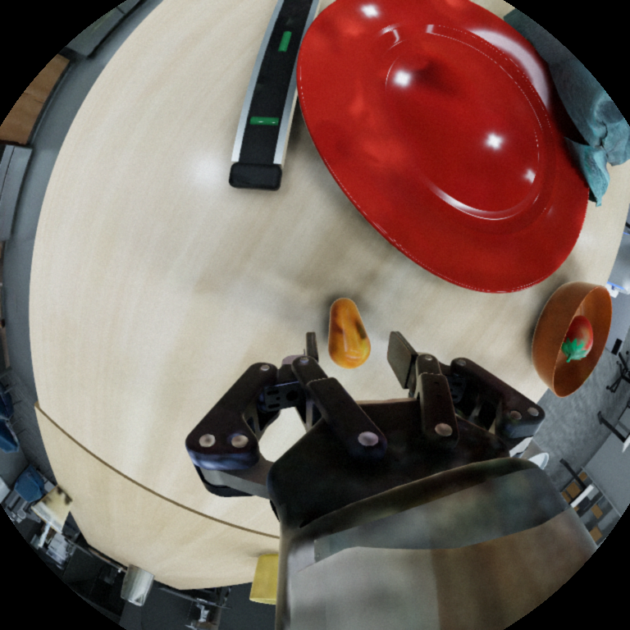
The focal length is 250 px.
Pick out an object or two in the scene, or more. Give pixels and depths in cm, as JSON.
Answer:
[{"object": "orange bowl", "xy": [572, 372], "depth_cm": 17.8}, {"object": "orange toy food", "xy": [346, 332], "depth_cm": 15.4}]

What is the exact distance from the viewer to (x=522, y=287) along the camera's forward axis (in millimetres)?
139

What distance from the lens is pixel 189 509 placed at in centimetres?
27.2

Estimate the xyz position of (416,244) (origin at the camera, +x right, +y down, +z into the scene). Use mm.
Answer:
(58, -41, 133)

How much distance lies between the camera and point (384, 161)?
0.420 feet

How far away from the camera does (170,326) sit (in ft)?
0.573

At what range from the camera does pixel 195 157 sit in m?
0.135

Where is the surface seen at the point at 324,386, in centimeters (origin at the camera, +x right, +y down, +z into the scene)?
(0.4, 2.7, 9.1)

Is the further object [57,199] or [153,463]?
[153,463]

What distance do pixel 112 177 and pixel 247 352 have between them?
0.181 m

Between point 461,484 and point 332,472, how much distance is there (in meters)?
0.040

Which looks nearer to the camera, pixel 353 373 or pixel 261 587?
pixel 353 373

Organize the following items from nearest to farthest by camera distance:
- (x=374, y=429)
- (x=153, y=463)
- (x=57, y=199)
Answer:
(x=374, y=429), (x=57, y=199), (x=153, y=463)

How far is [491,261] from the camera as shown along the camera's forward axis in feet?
0.464

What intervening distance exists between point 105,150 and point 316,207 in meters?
0.186

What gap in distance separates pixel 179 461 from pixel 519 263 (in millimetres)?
381

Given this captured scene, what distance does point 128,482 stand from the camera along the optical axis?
0.834 ft

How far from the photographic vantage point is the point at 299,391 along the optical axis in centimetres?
11.4
